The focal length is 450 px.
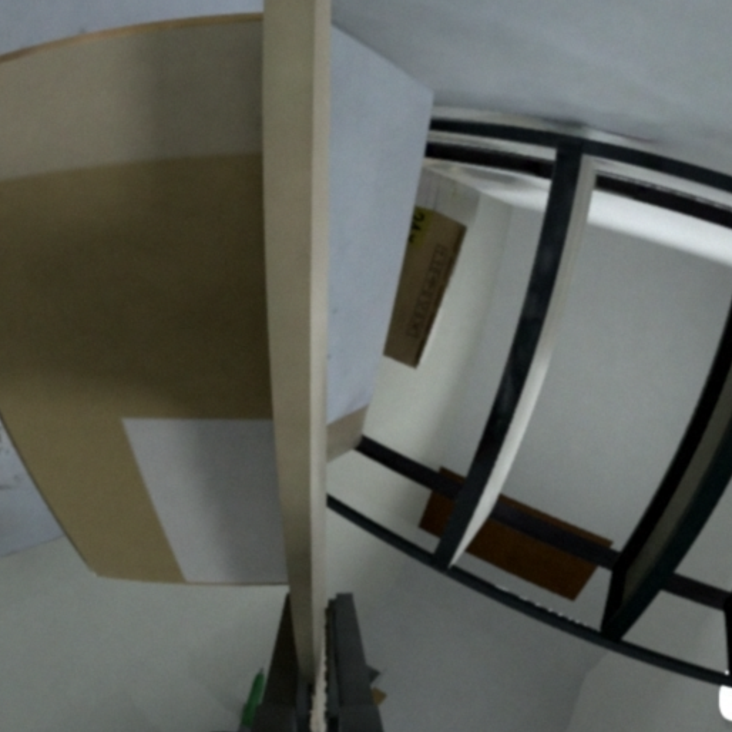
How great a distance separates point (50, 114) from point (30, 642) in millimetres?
1908

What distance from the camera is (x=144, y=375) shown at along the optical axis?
0.540ft

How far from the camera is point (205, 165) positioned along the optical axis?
4.83 inches

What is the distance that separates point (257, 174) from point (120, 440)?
0.14 metres

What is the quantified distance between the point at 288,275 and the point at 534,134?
783mm

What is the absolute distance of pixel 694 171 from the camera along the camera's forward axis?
20.60 inches

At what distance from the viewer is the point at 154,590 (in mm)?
1623

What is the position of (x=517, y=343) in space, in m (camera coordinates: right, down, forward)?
(0.264, -0.033, 0.750)

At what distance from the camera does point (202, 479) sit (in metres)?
0.20

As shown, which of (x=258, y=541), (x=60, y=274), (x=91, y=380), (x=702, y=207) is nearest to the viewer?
(x=60, y=274)

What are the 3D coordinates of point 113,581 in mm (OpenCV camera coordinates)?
(-934, 870, 1403)

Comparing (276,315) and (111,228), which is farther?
(111,228)

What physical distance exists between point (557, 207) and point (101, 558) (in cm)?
74.7

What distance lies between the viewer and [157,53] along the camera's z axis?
9.8 cm

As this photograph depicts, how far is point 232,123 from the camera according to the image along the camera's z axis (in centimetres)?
11.6

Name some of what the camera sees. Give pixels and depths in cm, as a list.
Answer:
- brown cardboard box (138, 157): 11.7 cm

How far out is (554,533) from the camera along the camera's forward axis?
3.595 ft

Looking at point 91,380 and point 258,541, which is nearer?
point 91,380
